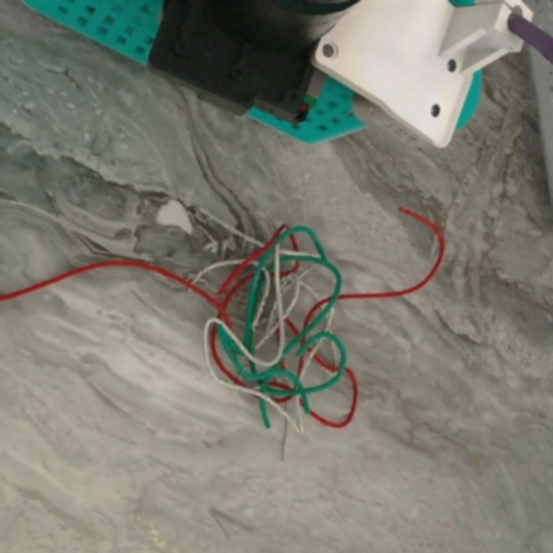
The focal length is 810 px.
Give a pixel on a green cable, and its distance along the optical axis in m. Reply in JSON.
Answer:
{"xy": [338, 278], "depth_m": 0.434}

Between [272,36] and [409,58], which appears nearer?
[272,36]

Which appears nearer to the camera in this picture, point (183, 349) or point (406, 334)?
point (183, 349)

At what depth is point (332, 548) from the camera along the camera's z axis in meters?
0.43

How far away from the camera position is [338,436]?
0.46m

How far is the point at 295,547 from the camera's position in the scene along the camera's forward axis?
16.60 inches

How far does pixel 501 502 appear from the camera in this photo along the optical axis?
503mm

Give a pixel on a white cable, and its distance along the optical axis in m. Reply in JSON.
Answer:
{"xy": [281, 324], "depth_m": 0.415}

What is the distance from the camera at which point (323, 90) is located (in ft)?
1.35

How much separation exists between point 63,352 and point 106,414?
3.7 centimetres

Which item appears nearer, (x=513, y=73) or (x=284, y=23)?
(x=284, y=23)

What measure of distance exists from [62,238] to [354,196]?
20.1 centimetres

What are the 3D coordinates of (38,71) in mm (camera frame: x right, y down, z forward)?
(-130, -112, 440)

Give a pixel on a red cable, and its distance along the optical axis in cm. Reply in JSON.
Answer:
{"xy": [18, 293], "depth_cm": 38.9}

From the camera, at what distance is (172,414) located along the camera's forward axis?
0.41m

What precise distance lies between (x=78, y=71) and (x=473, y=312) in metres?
0.30

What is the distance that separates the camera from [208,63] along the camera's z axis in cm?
30.2

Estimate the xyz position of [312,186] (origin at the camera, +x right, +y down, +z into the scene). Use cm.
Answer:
(2.3, -5.7, 51.3)

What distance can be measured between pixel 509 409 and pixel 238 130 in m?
0.26

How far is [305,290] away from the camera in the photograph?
48.2cm
